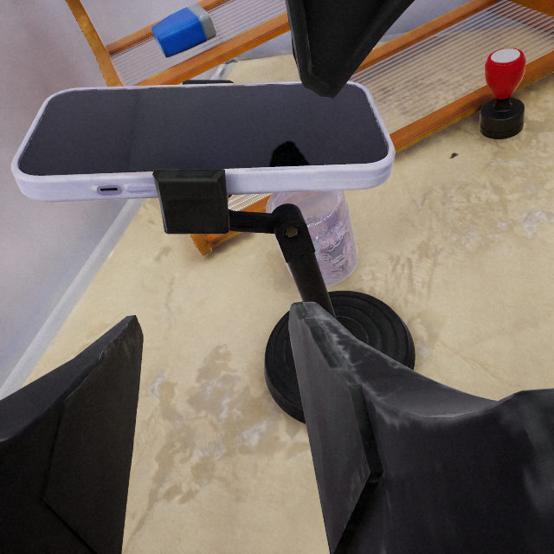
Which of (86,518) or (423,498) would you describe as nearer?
(423,498)

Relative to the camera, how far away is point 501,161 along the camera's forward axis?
1.529 feet

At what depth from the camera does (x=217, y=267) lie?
1.579ft

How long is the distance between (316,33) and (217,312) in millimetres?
329

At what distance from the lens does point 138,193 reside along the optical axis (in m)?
0.188

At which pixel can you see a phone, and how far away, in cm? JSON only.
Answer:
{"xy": [312, 136], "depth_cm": 20.4}

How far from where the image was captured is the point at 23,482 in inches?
2.85

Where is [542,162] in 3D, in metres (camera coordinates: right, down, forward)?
(0.243, -0.105, 0.450)

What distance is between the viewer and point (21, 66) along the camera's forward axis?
0.483 m

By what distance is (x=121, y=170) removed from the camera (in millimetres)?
187

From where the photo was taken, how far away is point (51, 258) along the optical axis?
52.7 centimetres

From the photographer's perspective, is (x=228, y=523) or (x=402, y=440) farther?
(x=228, y=523)

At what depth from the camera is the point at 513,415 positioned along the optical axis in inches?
1.54

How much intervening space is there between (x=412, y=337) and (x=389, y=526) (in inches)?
12.09

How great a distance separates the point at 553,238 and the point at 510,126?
0.456 feet

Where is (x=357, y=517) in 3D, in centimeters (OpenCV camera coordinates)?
(1.5, 4.6, 9.4)

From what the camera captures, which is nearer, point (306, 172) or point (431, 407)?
point (431, 407)

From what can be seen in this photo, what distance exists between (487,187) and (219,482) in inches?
13.41
